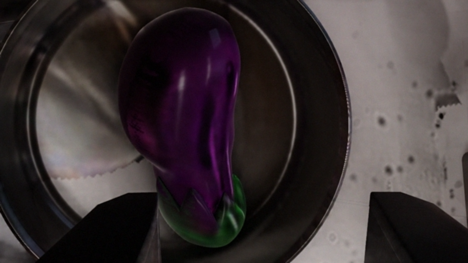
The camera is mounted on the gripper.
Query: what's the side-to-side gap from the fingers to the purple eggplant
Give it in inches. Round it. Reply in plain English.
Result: Around 1 inch to the left.
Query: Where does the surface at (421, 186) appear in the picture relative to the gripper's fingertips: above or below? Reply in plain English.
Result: The surface at (421, 186) appears above the gripper's fingertips in the picture.
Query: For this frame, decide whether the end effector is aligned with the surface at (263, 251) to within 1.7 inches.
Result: Yes.
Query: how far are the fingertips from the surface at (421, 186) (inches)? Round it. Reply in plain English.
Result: About 4 inches.
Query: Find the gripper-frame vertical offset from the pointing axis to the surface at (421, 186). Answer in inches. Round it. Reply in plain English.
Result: It's 1 inch down.
